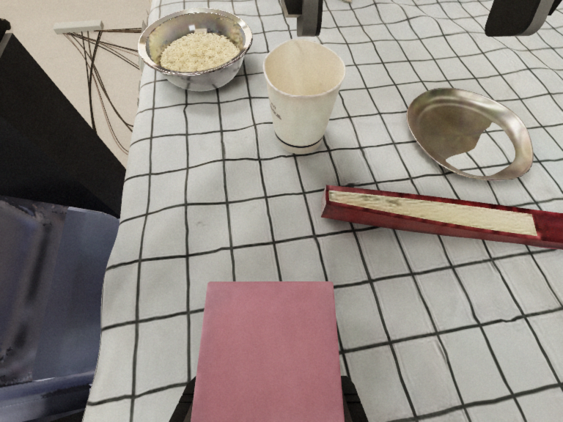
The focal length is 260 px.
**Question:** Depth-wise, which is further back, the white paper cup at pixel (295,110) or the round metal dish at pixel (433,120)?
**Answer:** round metal dish

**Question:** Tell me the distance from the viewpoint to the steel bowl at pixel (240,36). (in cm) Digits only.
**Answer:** 33.3

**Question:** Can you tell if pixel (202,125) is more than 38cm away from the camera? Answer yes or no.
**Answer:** no

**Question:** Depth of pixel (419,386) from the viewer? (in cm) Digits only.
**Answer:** 18.9

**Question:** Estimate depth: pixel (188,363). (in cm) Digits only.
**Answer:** 19.1

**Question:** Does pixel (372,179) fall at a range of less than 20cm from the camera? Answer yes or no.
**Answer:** no

